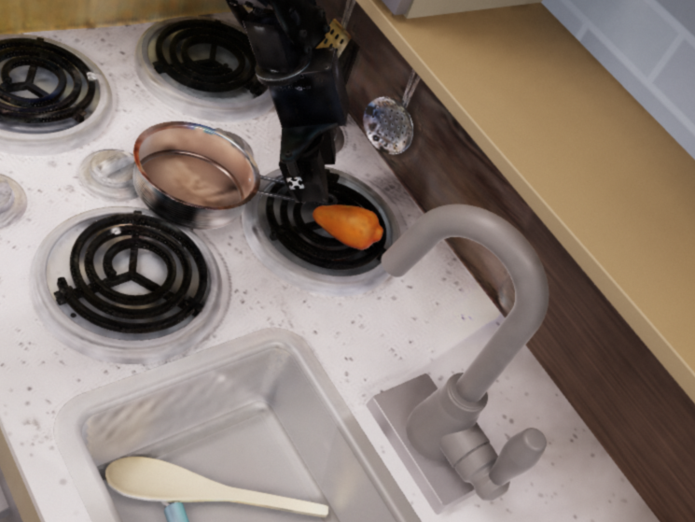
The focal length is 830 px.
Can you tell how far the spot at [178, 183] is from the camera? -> 661 mm
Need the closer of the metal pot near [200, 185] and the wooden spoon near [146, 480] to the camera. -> The wooden spoon
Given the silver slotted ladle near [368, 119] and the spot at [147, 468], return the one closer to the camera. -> The spot at [147, 468]
